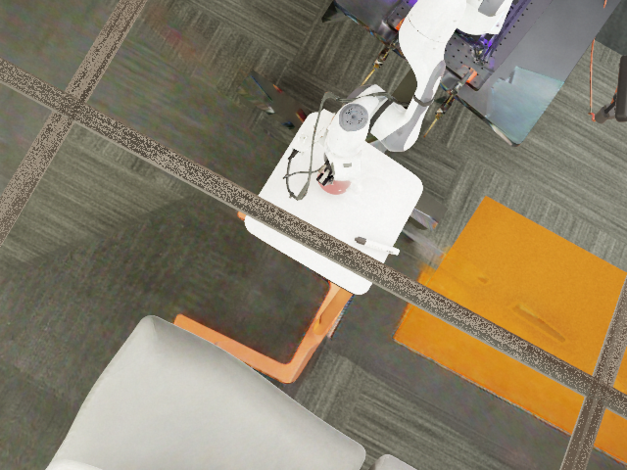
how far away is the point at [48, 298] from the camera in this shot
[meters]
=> 4.48 m.
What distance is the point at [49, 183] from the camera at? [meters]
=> 4.63 m.
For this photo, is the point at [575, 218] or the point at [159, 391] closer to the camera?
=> The point at [159, 391].
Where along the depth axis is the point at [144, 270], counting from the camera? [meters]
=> 4.61 m.
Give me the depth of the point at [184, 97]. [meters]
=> 4.89 m.
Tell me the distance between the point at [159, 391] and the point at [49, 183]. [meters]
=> 0.90 m.
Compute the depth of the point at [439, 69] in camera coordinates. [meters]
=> 3.73 m.
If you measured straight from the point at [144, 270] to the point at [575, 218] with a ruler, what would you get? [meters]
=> 1.42 m.
